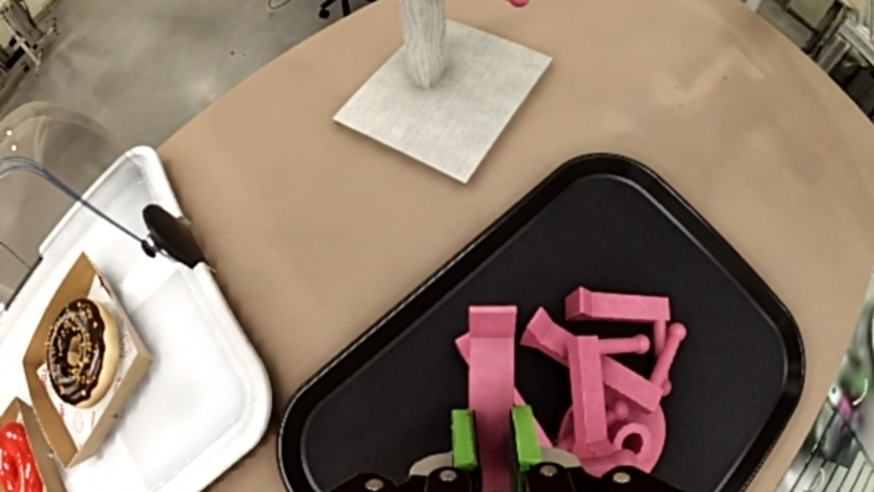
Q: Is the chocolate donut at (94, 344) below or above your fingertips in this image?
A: above
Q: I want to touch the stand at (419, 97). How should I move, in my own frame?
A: left by 2 inches, up by 7 inches and forward by 8 inches
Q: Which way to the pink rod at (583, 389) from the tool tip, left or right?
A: right
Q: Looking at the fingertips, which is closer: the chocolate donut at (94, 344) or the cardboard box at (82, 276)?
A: the chocolate donut
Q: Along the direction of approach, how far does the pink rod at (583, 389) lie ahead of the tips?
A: 2 inches
